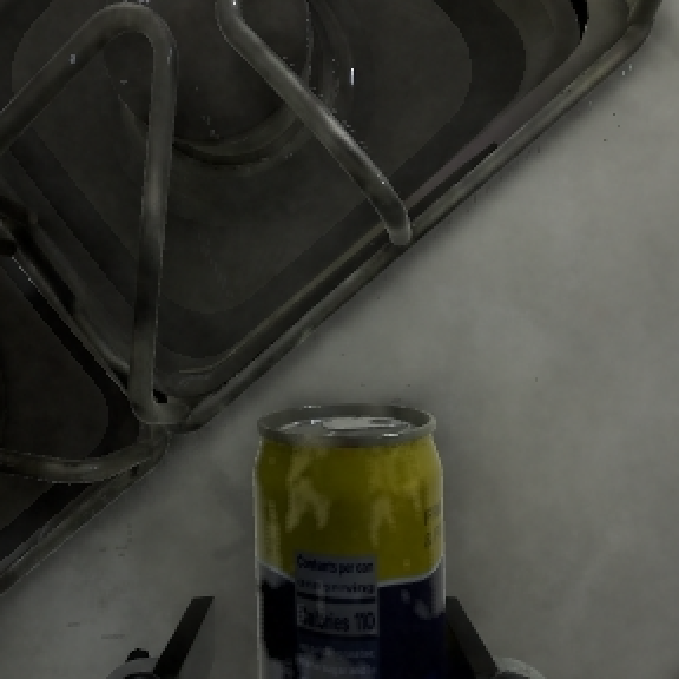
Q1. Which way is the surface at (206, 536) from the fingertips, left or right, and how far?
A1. 4.6 centimeters left

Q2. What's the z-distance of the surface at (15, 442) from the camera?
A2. Around 20.4 centimeters

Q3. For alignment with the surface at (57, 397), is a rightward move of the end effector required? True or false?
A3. False

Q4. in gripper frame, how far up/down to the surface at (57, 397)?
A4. 6.9 centimeters up

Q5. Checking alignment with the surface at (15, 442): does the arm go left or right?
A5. Left

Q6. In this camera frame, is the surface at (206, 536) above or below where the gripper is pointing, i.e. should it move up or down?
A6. Up

